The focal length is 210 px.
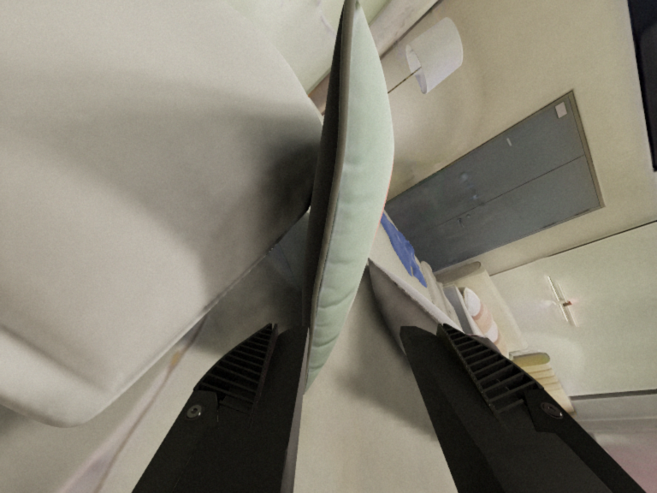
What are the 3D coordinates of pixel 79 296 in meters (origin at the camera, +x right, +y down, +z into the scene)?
(-0.148, 0.030, 0.127)

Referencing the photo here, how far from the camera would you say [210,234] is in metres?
0.176

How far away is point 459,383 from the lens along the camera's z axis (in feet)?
0.276

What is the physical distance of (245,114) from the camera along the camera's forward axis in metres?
0.214

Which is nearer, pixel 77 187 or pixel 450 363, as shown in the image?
pixel 450 363

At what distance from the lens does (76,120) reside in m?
0.124

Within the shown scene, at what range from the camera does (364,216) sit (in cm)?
19.1

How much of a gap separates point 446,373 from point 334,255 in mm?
120

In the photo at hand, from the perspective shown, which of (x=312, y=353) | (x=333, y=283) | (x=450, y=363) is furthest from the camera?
(x=312, y=353)

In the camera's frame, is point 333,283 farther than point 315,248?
Yes

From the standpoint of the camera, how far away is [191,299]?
18.0cm

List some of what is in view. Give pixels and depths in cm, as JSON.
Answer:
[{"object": "balloon print cushion", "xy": [332, 254], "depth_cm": 19.0}]

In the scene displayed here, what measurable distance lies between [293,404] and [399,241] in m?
1.317

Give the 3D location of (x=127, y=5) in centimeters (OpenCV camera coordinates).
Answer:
(-14.9, -17.9, 15.8)

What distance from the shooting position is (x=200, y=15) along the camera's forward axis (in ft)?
0.710

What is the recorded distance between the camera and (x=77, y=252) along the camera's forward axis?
124 millimetres

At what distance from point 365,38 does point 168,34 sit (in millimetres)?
177

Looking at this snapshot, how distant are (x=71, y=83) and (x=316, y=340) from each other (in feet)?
0.962
